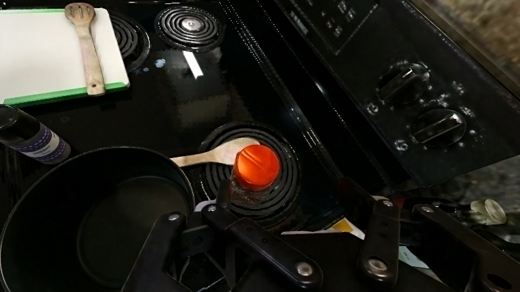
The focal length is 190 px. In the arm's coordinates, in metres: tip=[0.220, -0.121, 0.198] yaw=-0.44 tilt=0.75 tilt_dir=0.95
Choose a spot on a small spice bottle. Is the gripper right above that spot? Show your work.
Small spice bottle: pixel (45, 150)
Going straight down, the gripper lands at: (241, 214)
Gap right in the picture ≈ -0.303 m
Gap up in the picture ≈ 0.090 m
Picture right, in the arm's axes = (cos(yaw), sin(yaw)) = (cos(-0.44), sin(-0.44)) = (0.905, -0.426)
Picture up, in the arm's axes = (-sin(yaw), cos(yaw)) = (0.426, 0.905)
Move = gap right × picture right + gap up × picture up = -0.303 × (0.905, -0.426) + 0.090 × (0.426, 0.905) = (-0.236, 0.211) m
New position = tip + move = (0.220, -0.121) + (-0.236, 0.211) = (-0.016, 0.090) m
Distance to move = √((-0.236)² + 0.211²) = 0.317 m
Lined up (within 0.02 m)? 0.317 ≥ 0.02, so no
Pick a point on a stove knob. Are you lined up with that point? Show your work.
Stove knob: pixel (402, 86)
Going straight down, the gripper lands at: (241, 214)
Gap right in the picture ≈ 0.180 m
Gap up in the picture ≈ 0.134 m
Picture right, in the arm's axes = (cos(yaw), sin(yaw)) = (cos(-0.44), sin(-0.44)) = (0.905, -0.426)
Picture up, in the arm's axes = (-sin(yaw), cos(yaw)) = (0.426, 0.905)
Move = gap right × picture right + gap up × picture up = 0.180 × (0.905, -0.426) + 0.134 × (0.426, 0.905) = (0.220, 0.045) m
New position = tip + move = (0.220, -0.121) + (0.220, 0.045) = (0.440, -0.076) m
Distance to move = √(0.220² + 0.045²) = 0.225 m
Lined up (within 0.02 m)? 0.225 ≥ 0.02, so no
